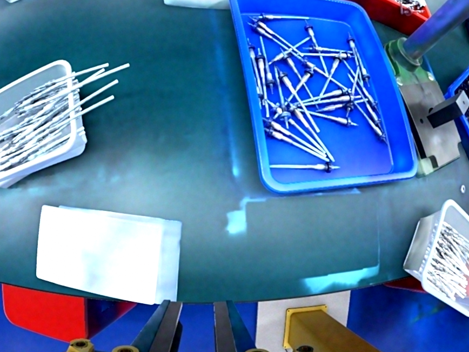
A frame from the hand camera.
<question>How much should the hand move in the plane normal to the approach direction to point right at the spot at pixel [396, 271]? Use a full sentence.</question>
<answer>The sideways and vertical offset from the gripper's axis to the spot at pixel [396, 271] is 11.1 in to the right and 1.0 in down.</answer>
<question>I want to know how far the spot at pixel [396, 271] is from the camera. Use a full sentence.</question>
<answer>Along the camera's viewing axis, the spot at pixel [396, 271] is 11.6 in out.</answer>
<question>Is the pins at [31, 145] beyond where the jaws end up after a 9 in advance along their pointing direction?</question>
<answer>no</answer>
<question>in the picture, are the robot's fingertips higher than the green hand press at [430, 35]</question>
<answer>No.</answer>
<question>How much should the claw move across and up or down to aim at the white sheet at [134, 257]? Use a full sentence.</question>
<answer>You point straight at the white sheet at [134, 257] after moving 3.1 in to the left and 0.5 in up.</answer>
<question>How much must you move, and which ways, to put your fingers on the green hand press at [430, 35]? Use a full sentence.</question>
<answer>Your fingertips get to the green hand press at [430, 35] if you move the hand 12.7 in to the right, 11.9 in up and 1.8 in forward.</answer>
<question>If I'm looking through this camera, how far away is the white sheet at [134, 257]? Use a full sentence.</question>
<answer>The white sheet at [134, 257] has a depth from the camera of 11.3 in.</answer>
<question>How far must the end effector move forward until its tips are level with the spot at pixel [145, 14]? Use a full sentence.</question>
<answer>Counting only the direction the gripper points, the spot at pixel [145, 14] is ahead of the jaw tips by 6.0 in.</answer>
